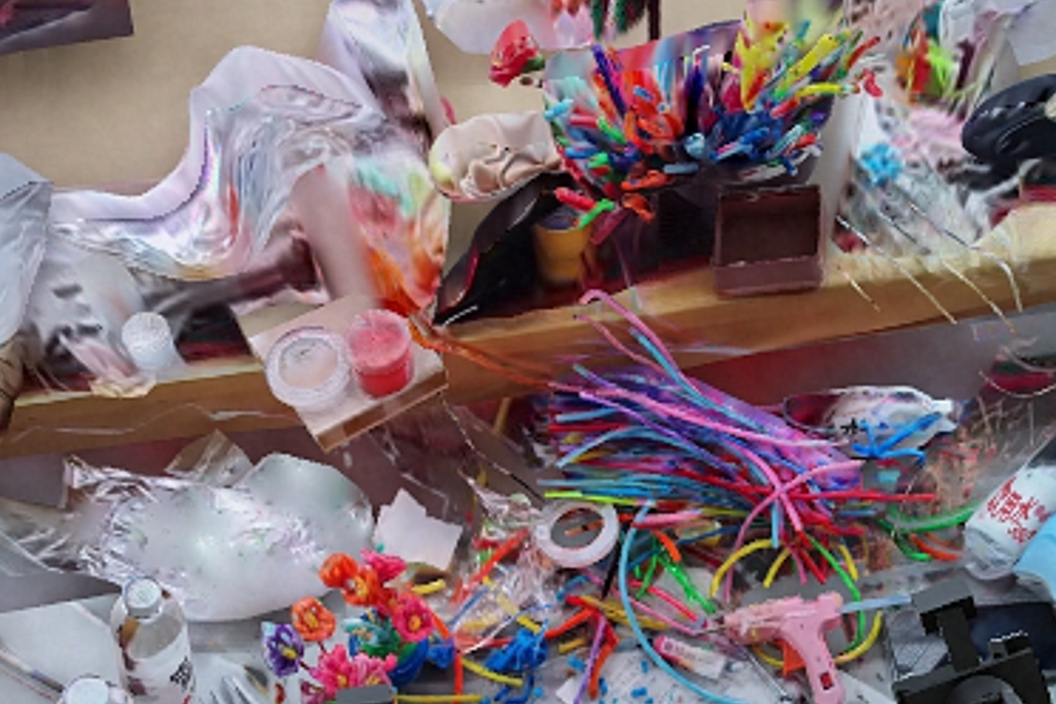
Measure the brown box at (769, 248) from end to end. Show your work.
Actual size ≈ 9.0 cm
Edge pixels: (764, 187), (773, 283)
Size in the image = √((773 - 764)² + (283 - 187)²) = 96 px
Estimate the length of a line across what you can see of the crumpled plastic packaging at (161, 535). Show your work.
Actual size ≈ 31.6 cm
Edge pixels: (31, 559), (368, 499)
Size in the image = √((368 - 31)² + (559 - 499)²) = 342 px
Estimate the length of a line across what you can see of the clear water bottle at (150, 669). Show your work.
Actual size ≈ 6.3 cm
Edge pixels: (119, 676), (192, 661)
Size in the image = √((192 - 119)² + (676 - 661)²) = 75 px
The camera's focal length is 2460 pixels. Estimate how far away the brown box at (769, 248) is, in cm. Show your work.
Distance = focal length × actual size / size in the image = 2460 × 9.0 / 96 = 230.6 cm
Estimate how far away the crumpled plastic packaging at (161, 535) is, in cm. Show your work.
Distance = focal length × actual size / size in the image = 2460 × 31.6 / 342 = 227.3 cm
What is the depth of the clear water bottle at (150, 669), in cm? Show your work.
Distance = focal length × actual size / size in the image = 2460 × 6.3 / 75 = 206.6 cm
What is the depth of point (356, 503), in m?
2.29
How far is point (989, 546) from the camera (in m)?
2.21
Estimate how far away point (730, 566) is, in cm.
224.5
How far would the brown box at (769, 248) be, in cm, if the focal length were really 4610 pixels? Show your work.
Distance = focal length × actual size / size in the image = 4610 × 9.0 / 96 = 432.2 cm
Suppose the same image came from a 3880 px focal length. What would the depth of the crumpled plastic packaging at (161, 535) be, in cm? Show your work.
Distance = focal length × actual size / size in the image = 3880 × 31.6 / 342 = 358.5 cm
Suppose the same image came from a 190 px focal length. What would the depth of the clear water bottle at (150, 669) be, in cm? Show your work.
Distance = focal length × actual size / size in the image = 190 × 6.3 / 75 = 16.0 cm
